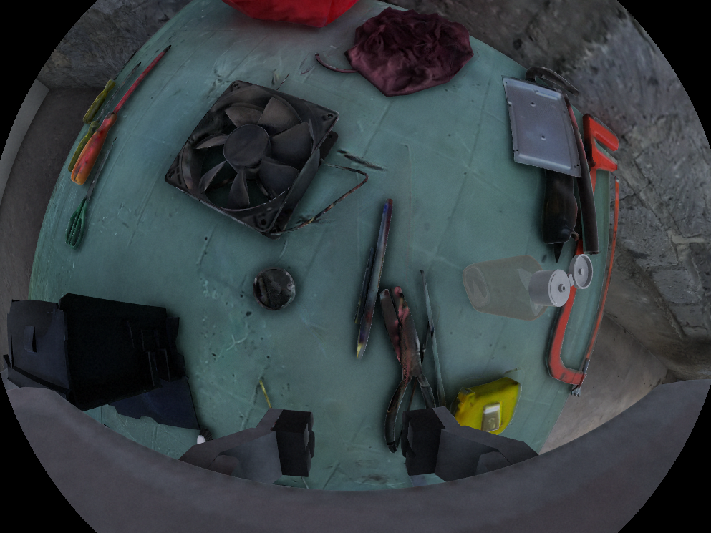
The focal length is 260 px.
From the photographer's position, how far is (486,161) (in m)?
0.239

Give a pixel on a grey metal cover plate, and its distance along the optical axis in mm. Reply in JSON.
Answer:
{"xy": [541, 120], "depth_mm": 230}

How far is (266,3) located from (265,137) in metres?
0.214

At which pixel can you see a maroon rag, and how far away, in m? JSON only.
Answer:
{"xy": [408, 51], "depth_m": 0.214}

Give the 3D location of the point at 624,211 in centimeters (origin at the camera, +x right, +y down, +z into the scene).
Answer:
(71.2, -14.7, 39.8)

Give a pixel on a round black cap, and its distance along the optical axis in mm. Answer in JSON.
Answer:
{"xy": [273, 285], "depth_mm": 207}

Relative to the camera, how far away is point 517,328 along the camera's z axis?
230 millimetres

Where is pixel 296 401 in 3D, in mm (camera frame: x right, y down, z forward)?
(-55, 124, 210)

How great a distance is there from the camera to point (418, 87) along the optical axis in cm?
23.3

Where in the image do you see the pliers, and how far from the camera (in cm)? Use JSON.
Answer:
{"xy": [407, 333], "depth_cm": 21.2}

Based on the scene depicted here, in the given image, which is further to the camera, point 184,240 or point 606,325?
point 606,325

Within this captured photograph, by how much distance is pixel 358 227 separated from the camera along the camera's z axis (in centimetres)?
22.4

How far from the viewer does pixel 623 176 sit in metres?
0.322

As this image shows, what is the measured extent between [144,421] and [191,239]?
23.0 cm

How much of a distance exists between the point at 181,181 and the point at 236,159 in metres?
0.054

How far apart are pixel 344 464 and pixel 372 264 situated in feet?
0.676

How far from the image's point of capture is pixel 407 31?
210 mm

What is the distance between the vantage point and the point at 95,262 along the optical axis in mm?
199

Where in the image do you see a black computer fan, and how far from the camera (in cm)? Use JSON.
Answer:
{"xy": [271, 149], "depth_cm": 19.7}

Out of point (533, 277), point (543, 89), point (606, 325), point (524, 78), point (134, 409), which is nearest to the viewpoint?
point (533, 277)

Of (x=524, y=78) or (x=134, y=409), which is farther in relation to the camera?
(x=524, y=78)

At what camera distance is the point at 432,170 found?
23.3 cm
